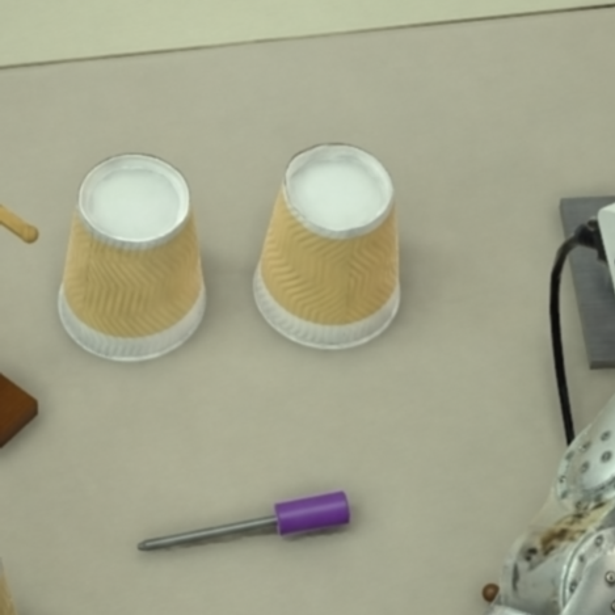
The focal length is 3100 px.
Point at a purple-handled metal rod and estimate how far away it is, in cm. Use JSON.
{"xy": [306, 517], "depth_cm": 143.2}
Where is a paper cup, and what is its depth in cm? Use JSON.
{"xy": [125, 315], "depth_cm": 146.8}
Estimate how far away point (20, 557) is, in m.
1.423
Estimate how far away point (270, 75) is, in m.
1.607
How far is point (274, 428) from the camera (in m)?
1.477
